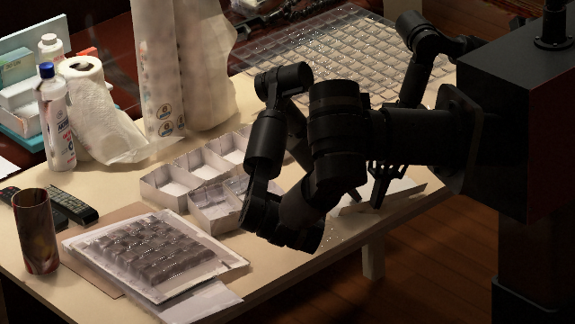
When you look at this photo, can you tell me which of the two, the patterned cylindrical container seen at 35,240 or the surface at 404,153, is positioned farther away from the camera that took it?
the patterned cylindrical container seen at 35,240

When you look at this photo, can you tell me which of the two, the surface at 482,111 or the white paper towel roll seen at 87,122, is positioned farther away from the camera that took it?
the white paper towel roll seen at 87,122

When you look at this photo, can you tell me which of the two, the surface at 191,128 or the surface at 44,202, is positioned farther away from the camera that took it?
the surface at 191,128

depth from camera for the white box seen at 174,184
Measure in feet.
11.1 feet

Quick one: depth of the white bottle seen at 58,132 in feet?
11.2 feet

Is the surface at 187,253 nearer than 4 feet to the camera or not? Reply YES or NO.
NO

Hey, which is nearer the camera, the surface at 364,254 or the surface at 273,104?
the surface at 273,104

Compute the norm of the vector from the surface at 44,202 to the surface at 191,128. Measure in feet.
2.0 feet

